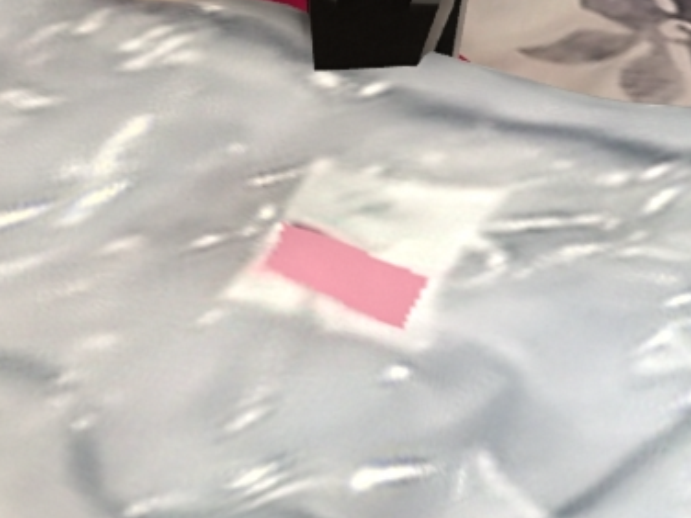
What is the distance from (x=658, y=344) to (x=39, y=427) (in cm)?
8.1

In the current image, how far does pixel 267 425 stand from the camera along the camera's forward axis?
686 mm

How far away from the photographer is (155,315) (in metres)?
0.696

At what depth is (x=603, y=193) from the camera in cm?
70.8

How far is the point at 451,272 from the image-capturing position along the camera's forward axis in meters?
0.700

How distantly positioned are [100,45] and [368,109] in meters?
0.039

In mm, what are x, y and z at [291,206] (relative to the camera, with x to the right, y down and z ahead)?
(-7, -7, 708)

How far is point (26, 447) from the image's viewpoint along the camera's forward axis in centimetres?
68.5

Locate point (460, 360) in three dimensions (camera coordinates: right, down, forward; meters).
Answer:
(0.015, 0.013, 0.691)

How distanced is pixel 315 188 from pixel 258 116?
1.5 cm

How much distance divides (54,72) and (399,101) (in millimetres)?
48

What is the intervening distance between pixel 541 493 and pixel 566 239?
39 millimetres

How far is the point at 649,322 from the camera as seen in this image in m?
0.694

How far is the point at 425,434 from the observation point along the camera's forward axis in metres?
0.685

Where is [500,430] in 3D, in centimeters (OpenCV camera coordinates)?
(2.0, 2.2, 68.7)

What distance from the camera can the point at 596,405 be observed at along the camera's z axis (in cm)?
68.9

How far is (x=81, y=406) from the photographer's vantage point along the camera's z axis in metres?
0.689

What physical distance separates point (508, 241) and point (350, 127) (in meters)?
0.029
